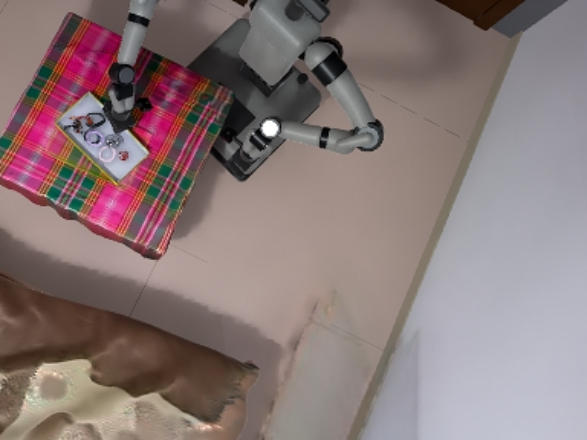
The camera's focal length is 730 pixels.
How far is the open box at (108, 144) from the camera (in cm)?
239.7
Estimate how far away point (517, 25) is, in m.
3.238
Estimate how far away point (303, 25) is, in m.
2.113
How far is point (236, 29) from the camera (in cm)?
289.9
